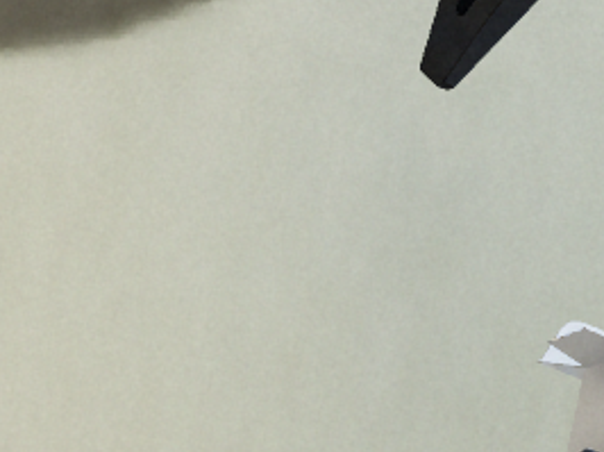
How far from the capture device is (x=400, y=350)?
1380 millimetres

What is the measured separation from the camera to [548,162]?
1.429 metres

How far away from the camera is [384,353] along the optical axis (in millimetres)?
1377

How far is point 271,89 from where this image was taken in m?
1.393

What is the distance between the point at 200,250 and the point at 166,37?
0.182 feet

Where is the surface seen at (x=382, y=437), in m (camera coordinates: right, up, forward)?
(0.019, -0.049, 1.366)

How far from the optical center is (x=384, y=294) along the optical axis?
4.542 ft

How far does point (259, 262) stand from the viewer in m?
1.369

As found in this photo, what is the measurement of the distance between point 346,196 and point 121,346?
0.082 metres

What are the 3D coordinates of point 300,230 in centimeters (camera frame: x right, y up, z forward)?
(0.0, -0.1, 137.9)

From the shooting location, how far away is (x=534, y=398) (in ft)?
4.576

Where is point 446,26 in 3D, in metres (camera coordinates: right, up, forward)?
(0.030, 0.042, 1.222)

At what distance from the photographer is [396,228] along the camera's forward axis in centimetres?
139.5

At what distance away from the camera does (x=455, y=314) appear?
1393mm
